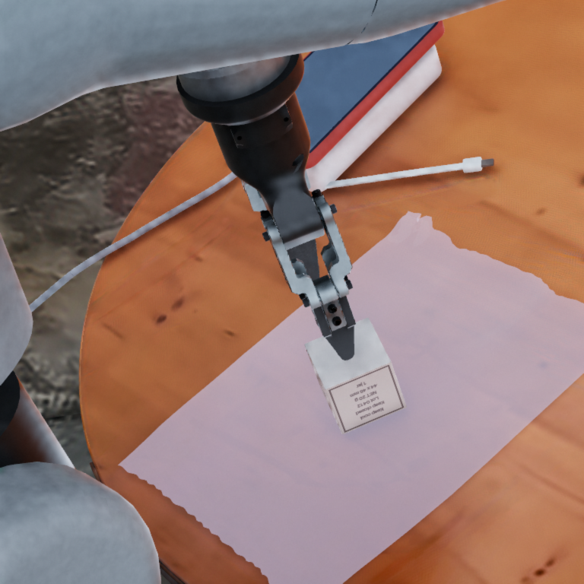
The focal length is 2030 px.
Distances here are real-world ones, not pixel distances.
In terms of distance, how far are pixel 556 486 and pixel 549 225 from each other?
0.224 meters

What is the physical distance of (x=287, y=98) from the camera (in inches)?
42.29

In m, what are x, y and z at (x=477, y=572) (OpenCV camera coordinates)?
(0.104, 0.157, 1.136)

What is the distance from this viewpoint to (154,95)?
6.228 ft

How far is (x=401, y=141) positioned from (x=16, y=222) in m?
0.686

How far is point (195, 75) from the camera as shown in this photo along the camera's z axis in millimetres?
1055

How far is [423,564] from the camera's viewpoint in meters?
1.151

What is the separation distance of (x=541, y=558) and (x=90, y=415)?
334mm

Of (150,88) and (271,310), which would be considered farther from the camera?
(150,88)

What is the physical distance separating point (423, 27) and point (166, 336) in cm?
29.9

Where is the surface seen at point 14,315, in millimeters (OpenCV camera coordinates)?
(-122, 11, 893)

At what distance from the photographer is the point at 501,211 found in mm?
1350

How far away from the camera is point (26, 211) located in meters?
2.008

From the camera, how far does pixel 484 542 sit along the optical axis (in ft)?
3.774

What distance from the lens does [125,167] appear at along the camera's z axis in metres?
1.958

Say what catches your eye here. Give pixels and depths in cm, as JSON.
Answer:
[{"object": "small white box", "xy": [377, 393], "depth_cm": 122.6}, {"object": "light grey charging cable", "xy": [133, 237], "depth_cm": 143.2}]

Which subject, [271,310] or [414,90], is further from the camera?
[414,90]
